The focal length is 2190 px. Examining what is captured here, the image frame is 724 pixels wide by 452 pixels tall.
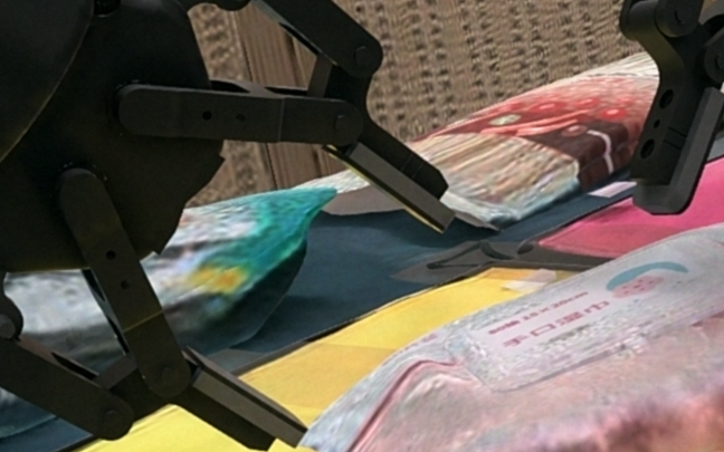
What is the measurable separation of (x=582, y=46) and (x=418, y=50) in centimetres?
21.5

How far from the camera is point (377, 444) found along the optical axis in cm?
62.9

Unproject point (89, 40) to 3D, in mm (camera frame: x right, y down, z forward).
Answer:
(-70, -47, 565)

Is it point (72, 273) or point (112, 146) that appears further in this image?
point (72, 273)

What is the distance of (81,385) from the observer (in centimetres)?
58.2

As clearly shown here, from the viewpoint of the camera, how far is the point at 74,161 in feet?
1.87

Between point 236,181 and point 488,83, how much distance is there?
231mm

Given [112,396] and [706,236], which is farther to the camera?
[706,236]

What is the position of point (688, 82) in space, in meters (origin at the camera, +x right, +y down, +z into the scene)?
(0.095, -0.042, 0.633)

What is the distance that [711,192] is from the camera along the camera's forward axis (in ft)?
2.82

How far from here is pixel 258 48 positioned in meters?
1.27

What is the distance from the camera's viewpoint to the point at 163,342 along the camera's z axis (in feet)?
1.93

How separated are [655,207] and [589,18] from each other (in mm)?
943

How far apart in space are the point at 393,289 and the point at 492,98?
23.74 inches

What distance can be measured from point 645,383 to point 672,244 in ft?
0.27

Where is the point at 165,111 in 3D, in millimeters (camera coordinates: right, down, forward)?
(-50, -30, 566)

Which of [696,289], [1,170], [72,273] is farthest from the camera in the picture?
[72,273]

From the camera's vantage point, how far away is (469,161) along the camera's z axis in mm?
948

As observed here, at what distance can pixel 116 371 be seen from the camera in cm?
59.7

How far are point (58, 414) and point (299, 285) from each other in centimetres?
31.6

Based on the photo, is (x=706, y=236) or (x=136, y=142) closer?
(x=136, y=142)

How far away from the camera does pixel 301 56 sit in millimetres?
1276

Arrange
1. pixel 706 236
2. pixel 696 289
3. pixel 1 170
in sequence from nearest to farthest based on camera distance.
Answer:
pixel 1 170
pixel 696 289
pixel 706 236
